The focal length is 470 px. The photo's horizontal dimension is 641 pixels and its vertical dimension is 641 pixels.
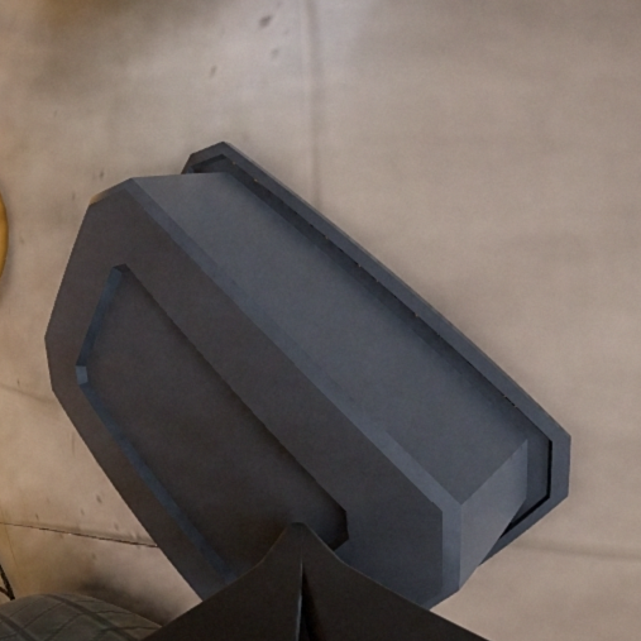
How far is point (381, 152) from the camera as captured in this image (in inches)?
5.85

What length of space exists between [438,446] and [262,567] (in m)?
0.050

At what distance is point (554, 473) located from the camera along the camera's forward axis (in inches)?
4.91

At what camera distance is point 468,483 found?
0.321 ft

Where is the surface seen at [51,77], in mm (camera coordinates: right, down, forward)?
(-184, -169, 257)

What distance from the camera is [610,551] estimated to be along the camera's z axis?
0.119 meters

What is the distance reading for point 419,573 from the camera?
94 mm

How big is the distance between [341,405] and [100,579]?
297mm

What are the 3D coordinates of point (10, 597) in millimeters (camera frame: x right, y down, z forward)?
(-377, 347, 421)

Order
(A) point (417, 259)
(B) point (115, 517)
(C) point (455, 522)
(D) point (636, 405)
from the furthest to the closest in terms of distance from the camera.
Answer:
(B) point (115, 517) → (A) point (417, 259) → (D) point (636, 405) → (C) point (455, 522)

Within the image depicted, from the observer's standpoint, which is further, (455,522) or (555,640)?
(555,640)

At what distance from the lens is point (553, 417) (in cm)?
12.8

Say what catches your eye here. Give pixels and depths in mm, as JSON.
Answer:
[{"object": "dark grey plastic tub", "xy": [196, 349], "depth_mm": 125}]

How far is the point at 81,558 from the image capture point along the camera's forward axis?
29.1 centimetres

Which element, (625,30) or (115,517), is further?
(115,517)

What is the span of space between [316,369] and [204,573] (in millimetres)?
82

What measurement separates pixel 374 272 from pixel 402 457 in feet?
0.225

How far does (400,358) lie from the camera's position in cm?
12.6
